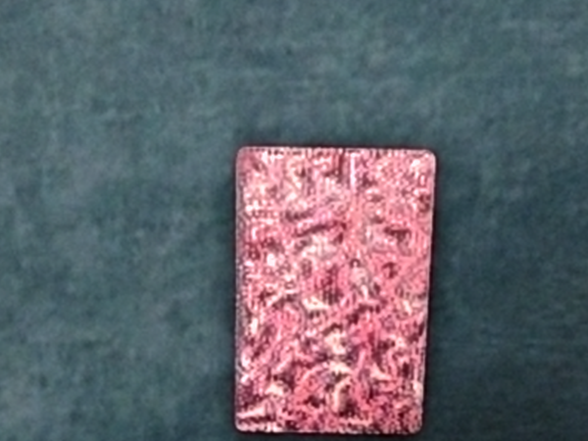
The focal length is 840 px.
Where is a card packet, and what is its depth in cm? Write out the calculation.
Pixel: (339, 230)
Edge pixels: (330, 431), (335, 148)
Size in pixels = sqrt((335 - 330)**2 + (431 - 148)**2) = 283 px
Actual size ~ 8.7 cm
Distance = focal length * actual size / size in pixels = 840 * 8.7 / 283 = 25.8 cm
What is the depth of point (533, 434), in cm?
27.0
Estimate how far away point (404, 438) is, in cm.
27.1
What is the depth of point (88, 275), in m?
0.261
